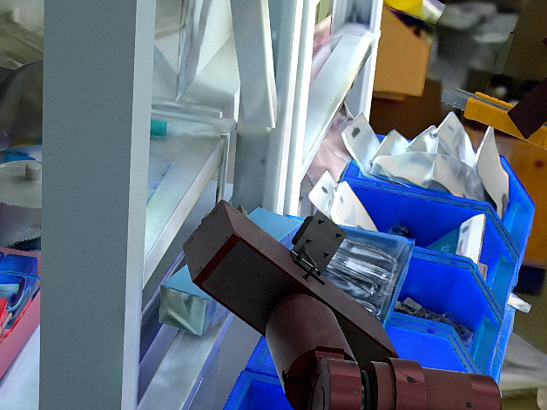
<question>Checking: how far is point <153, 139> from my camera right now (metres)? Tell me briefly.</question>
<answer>Estimated at 1.45 m.</answer>
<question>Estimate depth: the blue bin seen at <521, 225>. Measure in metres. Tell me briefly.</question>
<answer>Close to 1.75 m.</answer>
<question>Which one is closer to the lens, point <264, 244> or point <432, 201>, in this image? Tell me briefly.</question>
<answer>That would be point <264, 244>.</answer>
